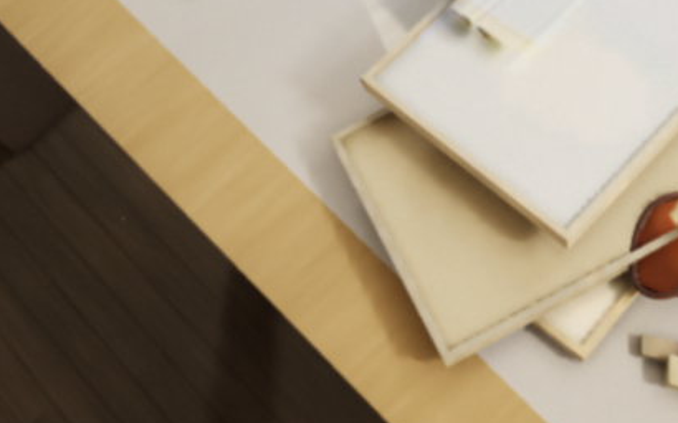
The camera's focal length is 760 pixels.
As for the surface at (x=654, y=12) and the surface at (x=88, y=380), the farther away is the surface at (x=88, y=380).
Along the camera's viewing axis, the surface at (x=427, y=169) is 628 millimetres out.
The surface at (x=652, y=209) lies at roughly 557 millimetres from the camera.
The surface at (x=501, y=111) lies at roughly 585 millimetres from the camera.
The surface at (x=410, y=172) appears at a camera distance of 631 millimetres.
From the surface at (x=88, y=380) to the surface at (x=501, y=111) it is 1423 millimetres.
